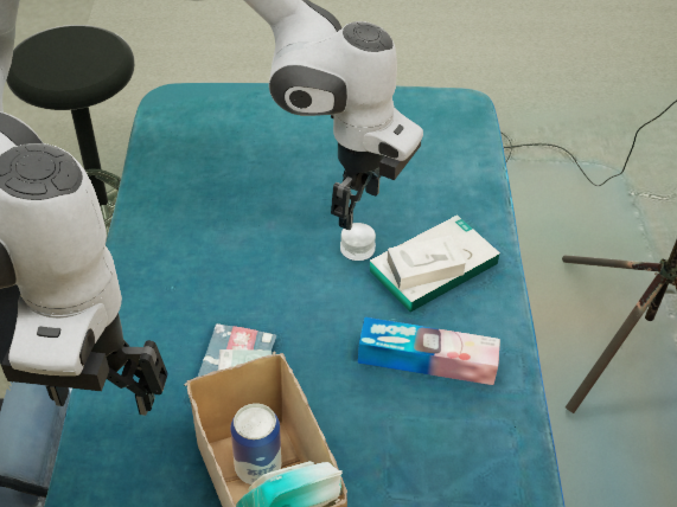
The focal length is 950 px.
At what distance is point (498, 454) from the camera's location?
134.5cm

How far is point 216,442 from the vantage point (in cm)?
134.4

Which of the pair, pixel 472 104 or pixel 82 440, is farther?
pixel 472 104

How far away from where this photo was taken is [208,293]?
1.540 metres

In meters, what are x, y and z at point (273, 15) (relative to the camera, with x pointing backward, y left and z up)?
(-1.381, 0.094, 0.344)

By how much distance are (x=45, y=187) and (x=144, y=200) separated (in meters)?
0.906

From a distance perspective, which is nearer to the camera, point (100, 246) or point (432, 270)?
point (100, 246)

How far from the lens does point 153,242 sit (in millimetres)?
1616

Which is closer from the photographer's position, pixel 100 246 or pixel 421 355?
pixel 100 246

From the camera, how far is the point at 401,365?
56.43 inches

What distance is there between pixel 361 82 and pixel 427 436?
1.670ft

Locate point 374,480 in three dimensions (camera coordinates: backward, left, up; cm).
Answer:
(-131.2, -4.9, -31.2)

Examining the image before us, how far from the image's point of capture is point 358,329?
4.903 feet

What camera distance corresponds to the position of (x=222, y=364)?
55.19 inches

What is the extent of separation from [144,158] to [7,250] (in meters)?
0.974

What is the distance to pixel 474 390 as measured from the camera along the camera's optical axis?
142.0 cm

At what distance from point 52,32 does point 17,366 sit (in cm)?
163.5
